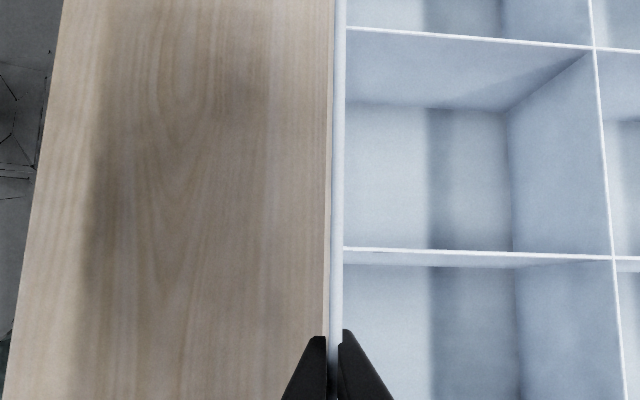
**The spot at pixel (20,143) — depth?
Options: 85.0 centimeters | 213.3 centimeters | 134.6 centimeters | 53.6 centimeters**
53.6 centimeters

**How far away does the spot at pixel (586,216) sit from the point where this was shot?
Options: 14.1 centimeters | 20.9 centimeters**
14.1 centimeters

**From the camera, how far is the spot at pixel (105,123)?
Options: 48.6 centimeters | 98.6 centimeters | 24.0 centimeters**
24.0 centimeters

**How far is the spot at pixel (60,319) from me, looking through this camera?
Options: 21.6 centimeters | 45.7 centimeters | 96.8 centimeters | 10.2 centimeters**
21.6 centimeters

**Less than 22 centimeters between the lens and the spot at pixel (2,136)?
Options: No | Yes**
No

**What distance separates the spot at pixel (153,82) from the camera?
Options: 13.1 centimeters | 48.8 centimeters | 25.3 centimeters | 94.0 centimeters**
25.3 centimeters

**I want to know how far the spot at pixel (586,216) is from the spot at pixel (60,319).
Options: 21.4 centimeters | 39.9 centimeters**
21.4 centimeters

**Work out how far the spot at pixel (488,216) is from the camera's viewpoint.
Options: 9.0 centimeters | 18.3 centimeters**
18.3 centimeters

